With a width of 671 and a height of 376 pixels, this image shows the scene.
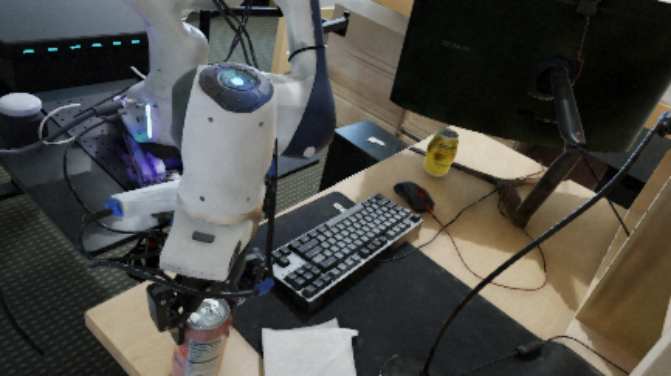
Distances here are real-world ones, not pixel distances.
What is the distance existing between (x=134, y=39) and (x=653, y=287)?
134.4 cm

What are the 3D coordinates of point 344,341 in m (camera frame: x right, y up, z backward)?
(0.017, -0.240, -0.771)

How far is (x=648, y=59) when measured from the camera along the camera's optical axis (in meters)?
1.073

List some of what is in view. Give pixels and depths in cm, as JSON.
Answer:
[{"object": "dark rectangular box", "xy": [78, 23], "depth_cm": 129.3}, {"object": "computer monitor", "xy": [527, 37], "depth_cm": 106.1}, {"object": "black computer mouse", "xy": [417, 197], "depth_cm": 111.2}]

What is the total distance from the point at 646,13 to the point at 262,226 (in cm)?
98.9

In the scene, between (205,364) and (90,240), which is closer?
(205,364)

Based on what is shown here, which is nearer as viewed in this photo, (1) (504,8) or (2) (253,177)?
(2) (253,177)

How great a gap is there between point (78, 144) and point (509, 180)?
106.2cm

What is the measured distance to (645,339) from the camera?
2.696ft

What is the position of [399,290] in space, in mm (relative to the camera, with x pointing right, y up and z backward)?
(121, -189, -898)

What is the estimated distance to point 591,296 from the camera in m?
0.862

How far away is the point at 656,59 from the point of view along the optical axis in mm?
1076

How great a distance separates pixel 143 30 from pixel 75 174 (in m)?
0.514

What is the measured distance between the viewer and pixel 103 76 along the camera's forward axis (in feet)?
4.391

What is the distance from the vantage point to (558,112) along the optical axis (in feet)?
3.316

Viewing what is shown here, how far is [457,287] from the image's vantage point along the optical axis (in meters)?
0.932

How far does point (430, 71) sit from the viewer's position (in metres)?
1.186

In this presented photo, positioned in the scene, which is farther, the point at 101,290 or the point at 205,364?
the point at 101,290
